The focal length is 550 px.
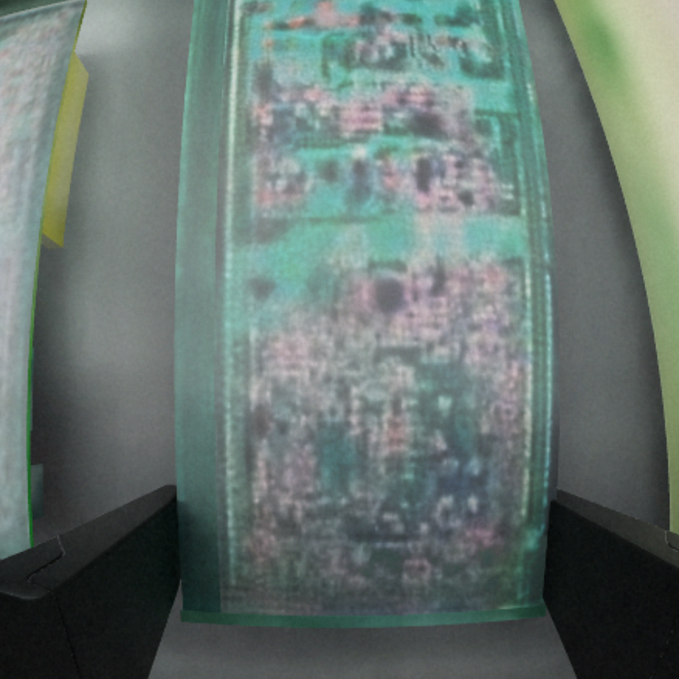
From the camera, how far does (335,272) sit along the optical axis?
0.096m

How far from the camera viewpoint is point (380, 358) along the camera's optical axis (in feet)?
0.310

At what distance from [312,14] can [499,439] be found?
92 mm

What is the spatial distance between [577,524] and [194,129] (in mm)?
100

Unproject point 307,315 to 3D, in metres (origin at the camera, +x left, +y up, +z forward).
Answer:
(0.006, 0.004, 0.095)

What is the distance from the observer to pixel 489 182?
98 mm

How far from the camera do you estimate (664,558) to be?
0.205 feet

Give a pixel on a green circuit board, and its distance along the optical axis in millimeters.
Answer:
(338, 391), 94 millimeters

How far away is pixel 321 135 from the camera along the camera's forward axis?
0.321ft

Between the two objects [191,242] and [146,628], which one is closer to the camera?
[146,628]

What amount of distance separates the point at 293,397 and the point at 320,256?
0.025m

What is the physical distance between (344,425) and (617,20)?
12.8 centimetres

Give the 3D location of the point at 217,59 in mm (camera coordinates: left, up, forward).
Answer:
(24, 57, 99)

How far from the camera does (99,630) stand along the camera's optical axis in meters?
0.061

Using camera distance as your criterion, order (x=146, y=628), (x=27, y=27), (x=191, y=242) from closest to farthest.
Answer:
(x=146, y=628) < (x=191, y=242) < (x=27, y=27)

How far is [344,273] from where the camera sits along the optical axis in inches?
3.77

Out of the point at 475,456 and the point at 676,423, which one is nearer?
the point at 475,456

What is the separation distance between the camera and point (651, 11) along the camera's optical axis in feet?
0.372
